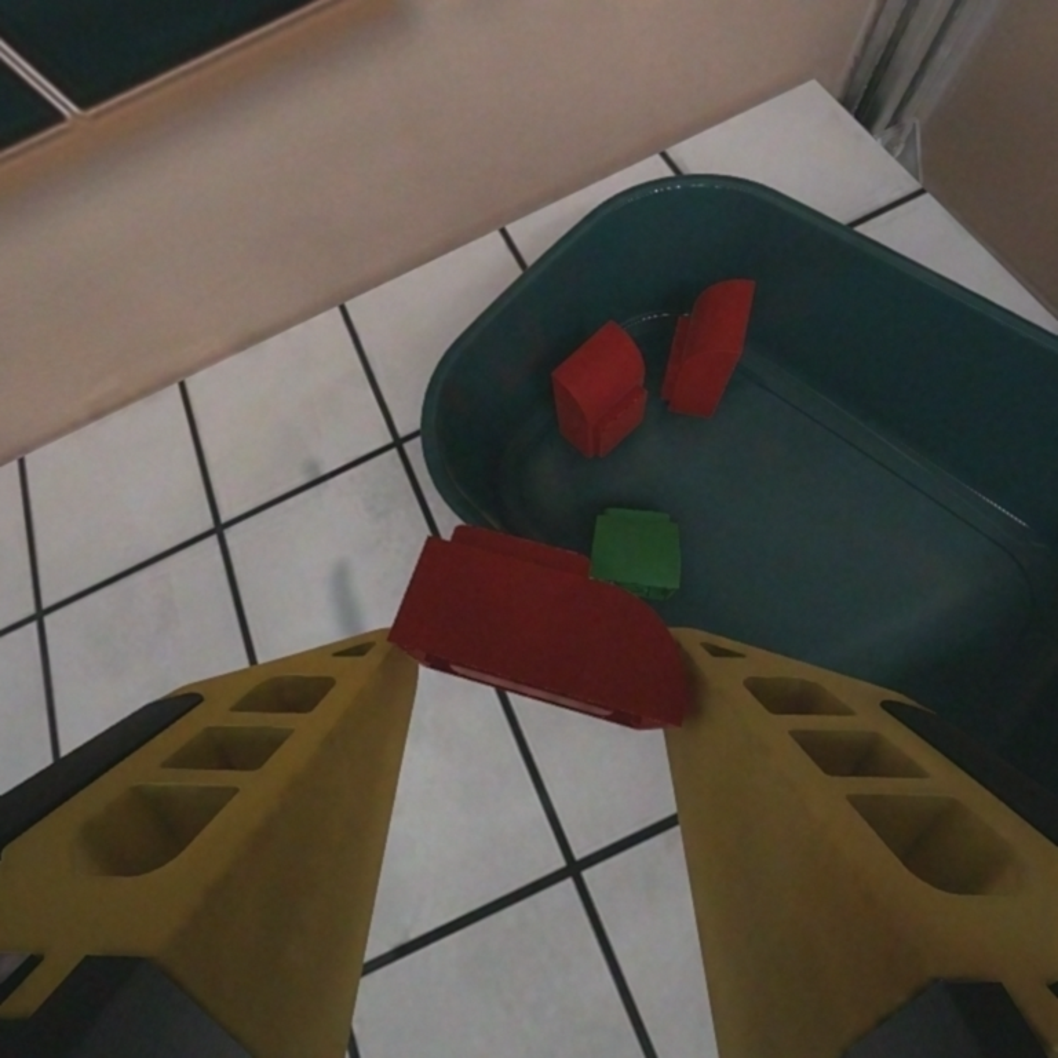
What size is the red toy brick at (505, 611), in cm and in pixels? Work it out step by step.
Real size: about 4.6 cm
Edge pixels: (409, 583), (683, 664)
Size in pixels = sqrt((683 - 409)^2 + (664 - 583)^2) = 286 px
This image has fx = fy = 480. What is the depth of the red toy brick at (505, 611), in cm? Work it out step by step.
Depth = focal length * real size / size in pixels = 480 * 4.6 / 286 = 7.7 cm
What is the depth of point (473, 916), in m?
0.183
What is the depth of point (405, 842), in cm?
19.3
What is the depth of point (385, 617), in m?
0.220
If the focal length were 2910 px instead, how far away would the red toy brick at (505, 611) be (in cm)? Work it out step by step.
Depth = focal length * real size / size in pixels = 2910 * 4.6 / 286 = 46.8 cm
